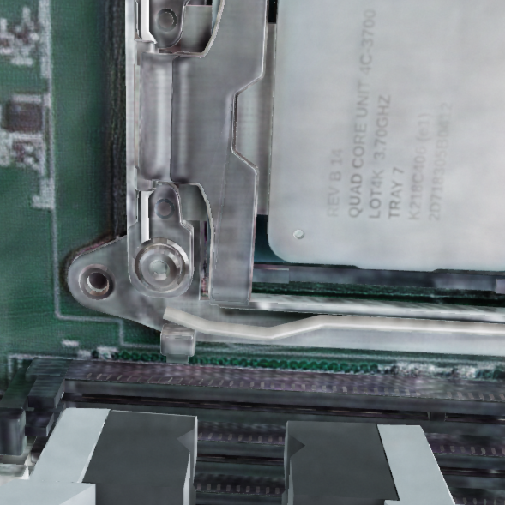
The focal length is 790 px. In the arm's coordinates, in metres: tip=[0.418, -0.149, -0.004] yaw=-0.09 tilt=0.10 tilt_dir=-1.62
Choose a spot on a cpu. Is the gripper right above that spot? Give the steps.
Cpu: pixel (383, 161)
Going straight down, the gripper lands at: (245, 315)
Gap right in the picture ≈ 0.019 m
Gap up in the picture ≈ 0.029 m
Picture right, in the arm's axes = (cos(yaw), sin(yaw)) = (cos(-0.09), sin(-0.09)) = (0.996, -0.090)
Picture up, in the arm's axes = (-sin(yaw), cos(yaw)) = (0.090, 0.996)
Move = gap right × picture right + gap up × picture up = 0.019 × (0.996, -0.090) + 0.029 × (0.090, 0.996) = (0.022, 0.027) m
New position = tip + move = (0.418, -0.149) + (0.022, 0.027) = (0.440, -0.122) m
Distance to move = √(0.022² + 0.027²) = 0.035 m
Lined up (within 0.02 m)? 0.035 ≥ 0.02, so no
